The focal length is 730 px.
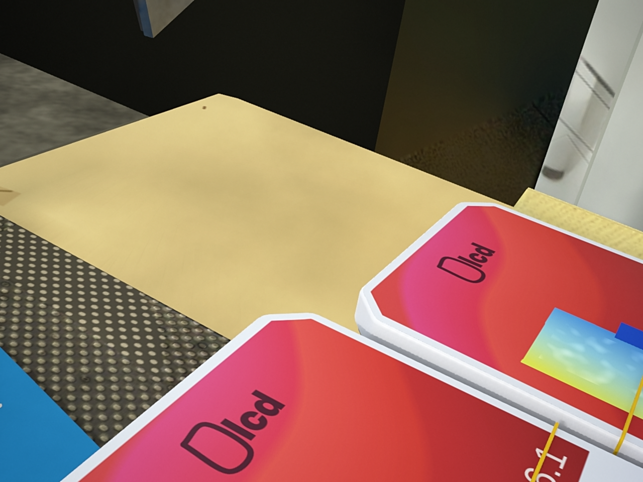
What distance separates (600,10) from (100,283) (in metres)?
0.996

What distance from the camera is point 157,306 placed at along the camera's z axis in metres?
0.390

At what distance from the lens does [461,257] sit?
221 mm

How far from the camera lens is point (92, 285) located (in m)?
0.397

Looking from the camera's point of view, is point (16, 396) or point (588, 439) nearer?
point (588, 439)

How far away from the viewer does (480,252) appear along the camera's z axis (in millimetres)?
225

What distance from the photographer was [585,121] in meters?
1.191

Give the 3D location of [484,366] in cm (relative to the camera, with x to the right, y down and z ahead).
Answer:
(4.0, 3.0, 17.8)

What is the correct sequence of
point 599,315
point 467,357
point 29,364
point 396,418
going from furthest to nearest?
point 29,364 → point 599,315 → point 467,357 → point 396,418

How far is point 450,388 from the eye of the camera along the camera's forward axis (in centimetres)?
16.9

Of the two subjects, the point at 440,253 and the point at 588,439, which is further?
the point at 440,253

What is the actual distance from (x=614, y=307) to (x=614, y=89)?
3.379 feet

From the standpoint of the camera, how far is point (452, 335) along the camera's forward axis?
187mm

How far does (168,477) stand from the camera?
13.6 centimetres

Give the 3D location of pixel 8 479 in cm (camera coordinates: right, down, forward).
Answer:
(-11.9, 9.1, 27.9)

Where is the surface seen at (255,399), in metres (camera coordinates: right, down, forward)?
(-0.014, 0.034, 0.157)

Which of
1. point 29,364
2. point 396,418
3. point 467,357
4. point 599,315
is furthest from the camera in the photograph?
point 29,364

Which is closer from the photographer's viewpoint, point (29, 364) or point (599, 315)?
point (599, 315)

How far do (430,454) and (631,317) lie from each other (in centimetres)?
8.9

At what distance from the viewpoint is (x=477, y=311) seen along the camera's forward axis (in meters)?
0.198

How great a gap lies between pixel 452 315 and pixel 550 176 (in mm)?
1142

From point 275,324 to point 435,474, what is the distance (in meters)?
0.054
